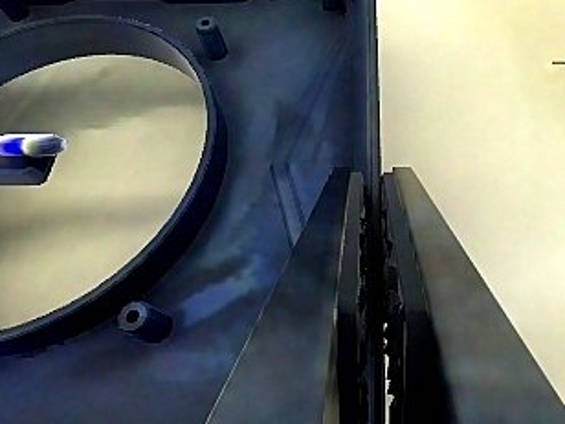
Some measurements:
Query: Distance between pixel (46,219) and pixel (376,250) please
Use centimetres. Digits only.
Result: 14.5
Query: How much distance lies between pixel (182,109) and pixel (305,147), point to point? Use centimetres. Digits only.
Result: 8.7
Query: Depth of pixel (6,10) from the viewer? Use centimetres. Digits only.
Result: 16.7
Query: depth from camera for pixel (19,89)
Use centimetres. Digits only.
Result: 21.1
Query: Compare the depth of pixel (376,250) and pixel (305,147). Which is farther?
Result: pixel (305,147)
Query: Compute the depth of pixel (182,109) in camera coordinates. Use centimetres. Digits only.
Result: 18.9
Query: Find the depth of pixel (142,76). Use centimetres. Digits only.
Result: 20.2
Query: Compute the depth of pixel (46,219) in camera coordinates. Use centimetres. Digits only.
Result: 17.7
